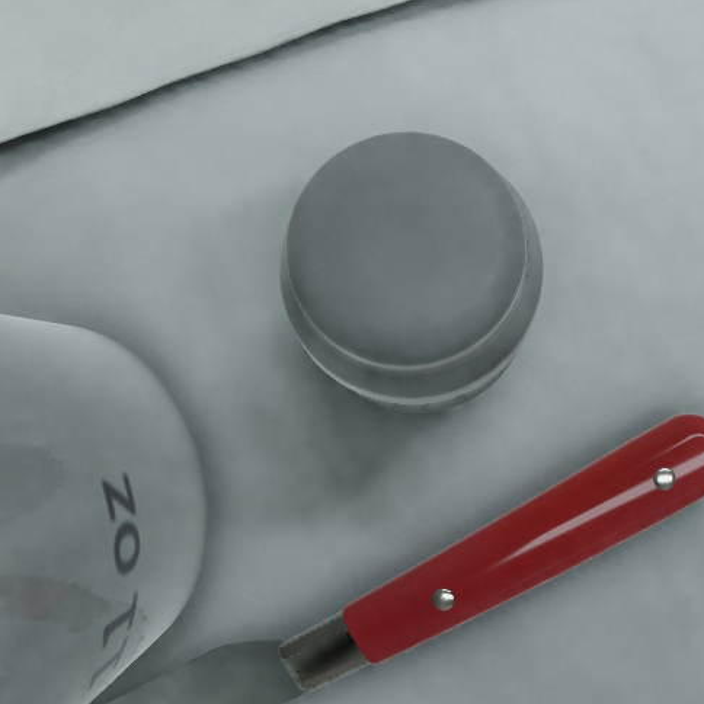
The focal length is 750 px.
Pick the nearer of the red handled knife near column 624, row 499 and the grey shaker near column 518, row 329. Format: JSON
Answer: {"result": "grey shaker"}
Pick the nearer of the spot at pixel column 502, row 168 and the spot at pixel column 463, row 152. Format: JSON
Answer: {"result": "spot at pixel column 463, row 152"}
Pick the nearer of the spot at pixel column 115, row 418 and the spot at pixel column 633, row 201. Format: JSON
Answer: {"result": "spot at pixel column 115, row 418"}
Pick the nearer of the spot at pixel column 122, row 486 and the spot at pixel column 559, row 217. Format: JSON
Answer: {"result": "spot at pixel column 122, row 486"}
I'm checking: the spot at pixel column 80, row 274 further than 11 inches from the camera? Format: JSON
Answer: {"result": false}
